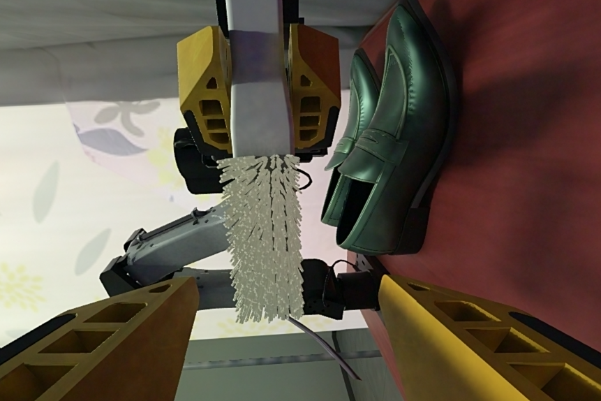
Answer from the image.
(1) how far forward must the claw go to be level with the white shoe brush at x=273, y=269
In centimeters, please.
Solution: ~2.3 centimeters.
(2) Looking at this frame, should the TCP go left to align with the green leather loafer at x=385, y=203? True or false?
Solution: False.
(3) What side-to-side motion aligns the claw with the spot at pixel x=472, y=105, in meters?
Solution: 0.169 meters to the right.
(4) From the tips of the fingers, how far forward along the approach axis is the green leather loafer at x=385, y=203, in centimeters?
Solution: ~17.8 centimeters.
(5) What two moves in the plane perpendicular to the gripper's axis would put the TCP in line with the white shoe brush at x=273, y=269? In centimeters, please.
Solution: 0.6 centimeters to the left, then 1.3 centimeters down.
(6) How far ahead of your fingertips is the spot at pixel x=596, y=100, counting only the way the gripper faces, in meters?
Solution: ~0.080 meters.
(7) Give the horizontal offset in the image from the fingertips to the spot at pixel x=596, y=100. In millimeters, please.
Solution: 173 millimeters to the right.
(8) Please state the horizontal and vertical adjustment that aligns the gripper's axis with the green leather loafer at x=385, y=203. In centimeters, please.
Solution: 11.6 centimeters to the right, then 5.7 centimeters down.
